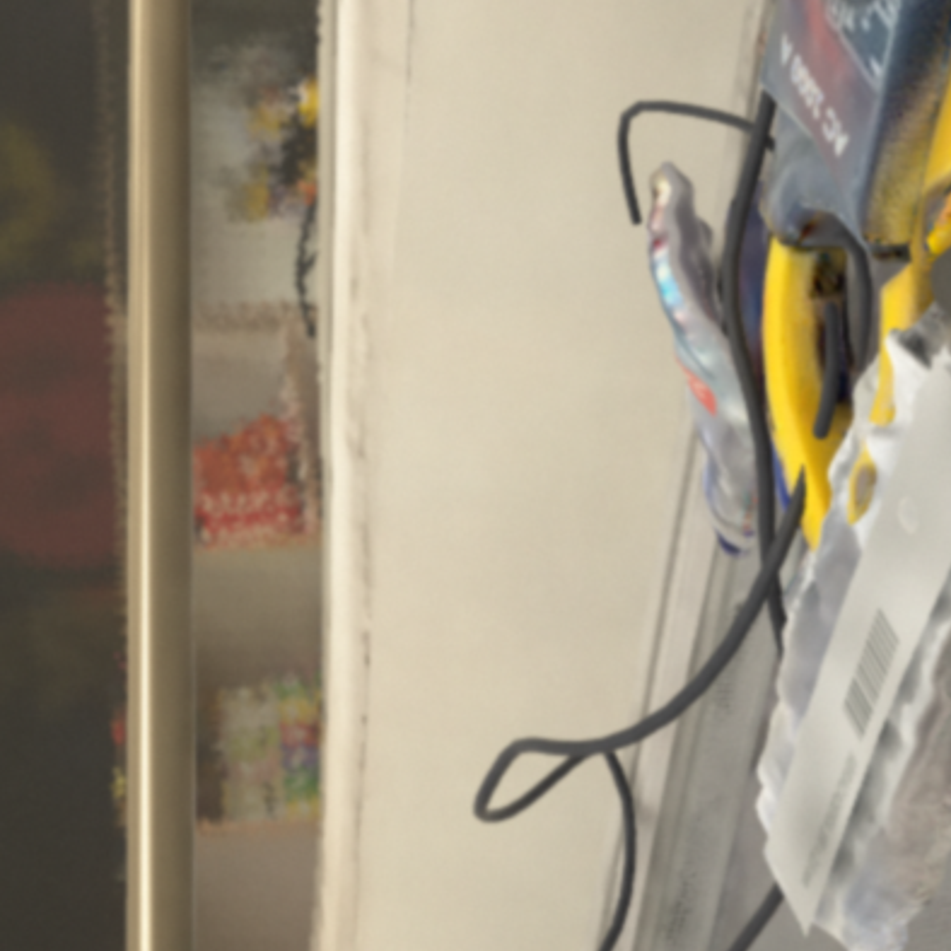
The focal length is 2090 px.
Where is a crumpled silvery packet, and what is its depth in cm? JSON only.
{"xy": [710, 368], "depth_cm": 53.4}
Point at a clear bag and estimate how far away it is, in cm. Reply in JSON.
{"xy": [865, 686], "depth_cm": 43.2}
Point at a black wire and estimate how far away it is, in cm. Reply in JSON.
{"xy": [744, 194], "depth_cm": 50.6}
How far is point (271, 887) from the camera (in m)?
1.04
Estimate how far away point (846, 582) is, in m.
0.45
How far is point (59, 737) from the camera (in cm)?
95.5
